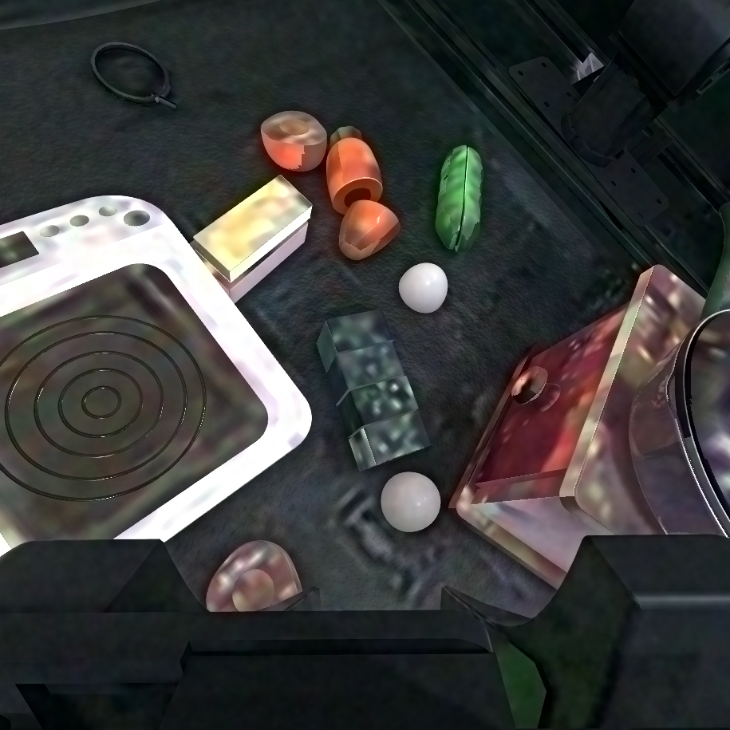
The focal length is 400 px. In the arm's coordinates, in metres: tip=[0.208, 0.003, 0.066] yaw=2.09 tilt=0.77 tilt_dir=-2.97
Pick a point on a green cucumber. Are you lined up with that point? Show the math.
Green cucumber: pixel (460, 183)
Spot straight below the gripper: (337, 570)
Offset right in the image ≈ 0.083 m
Offset up in the image ≈ 0.269 m
Image right, in the arm's axes = (cos(yaw), sin(yaw)) = (cos(2.09), sin(2.09)) = (-0.496, 0.868)
Image up, in the arm's axes = (-sin(yaw), cos(yaw)) = (-0.868, -0.496)
Move = offset right × image right + offset up × image up = 0.083 × (-0.496, 0.868) + 0.269 × (-0.868, -0.496) = (-0.275, -0.061) m
Goal = tip + move = (0.208, 0.003) + (-0.275, -0.061) = (-0.067, -0.058) m
Distance to move = √((-0.275)² + (-0.061)²) = 0.282 m
Lined up (within 0.02 m)? 0.282 ≥ 0.02, so no
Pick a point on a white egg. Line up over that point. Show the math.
White egg: pixel (415, 495)
Spot straight below the gripper: (337, 570)
Offset right in the image ≈ 0.039 m
Offset up in the image ≈ 0.040 m
Image right, in the arm's axes = (cos(yaw), sin(yaw)) = (cos(2.09), sin(2.09)) = (-0.496, 0.868)
Image up, in the arm's axes = (-sin(yaw), cos(yaw)) = (-0.868, -0.496)
Move = offset right × image right + offset up × image up = 0.039 × (-0.496, 0.868) + 0.040 × (-0.868, -0.496) = (-0.054, 0.014) m
Goal = tip + move = (0.208, 0.003) + (-0.054, 0.014) = (0.154, 0.017) m
Distance to move = √((-0.054)² + 0.014²) = 0.056 m
Lined up to begin with (within 0.02 m)? 0.056 ≥ 0.02, so no
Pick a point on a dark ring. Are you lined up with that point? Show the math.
Dark ring: pixel (107, 48)
Spot straight below the gripper: (337, 570)
Offset right in the image ≈ -0.168 m
Offset up in the image ≈ 0.341 m
Image right, in the arm's axes = (cos(yaw), sin(yaw)) = (cos(2.09), sin(2.09)) = (-0.496, 0.868)
Image up, in the arm's axes = (-sin(yaw), cos(yaw)) = (-0.868, -0.496)
Move = offset right × image right + offset up × image up = -0.168 × (-0.496, 0.868) + 0.341 × (-0.868, -0.496) = (-0.213, -0.315) m
Goal = tip + move = (0.208, 0.003) + (-0.213, -0.315) = (-0.005, -0.312) m
Distance to move = √((-0.213)² + (-0.315)²) = 0.380 m
Lined up (within 0.02 m)? 0.380 ≥ 0.02, so no
